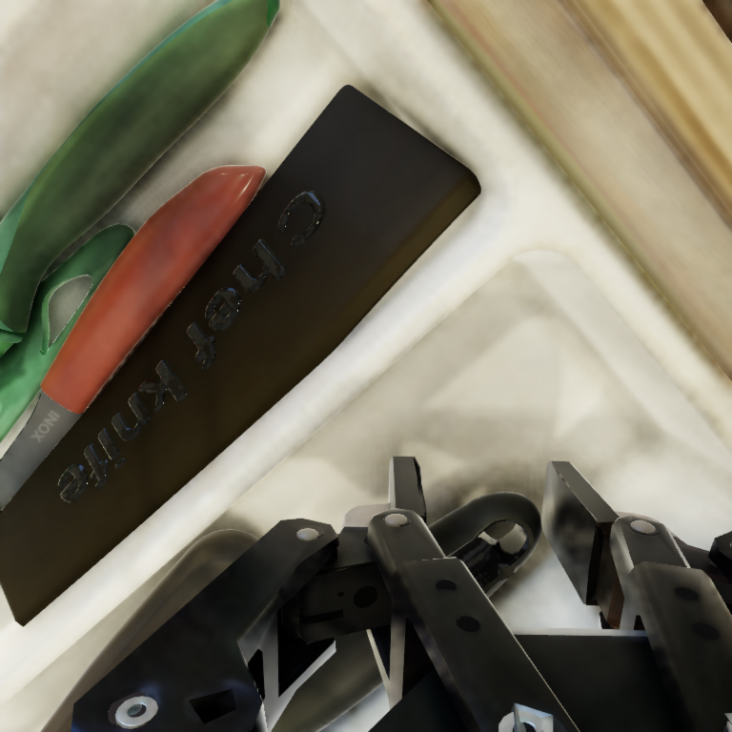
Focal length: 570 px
1. Horizontal alignment with the spot at (511, 446) requires moving which way, left or right? Tell me briefly.
Measured against the claw, the spot at (511, 446) lies right.
2. what sideways move puts the gripper in line with the spot at (383, 410) (millimeters)? Use a full sentence.
Laterally, the spot at (383, 410) lies away from the gripper tips by 28 millimetres to the left.
3. Sideways, where's the spot at (330, 473) compared to the fingertips (millimeters)? Use a full sentence.
Laterally, the spot at (330, 473) lies away from the gripper tips by 44 millimetres to the left.
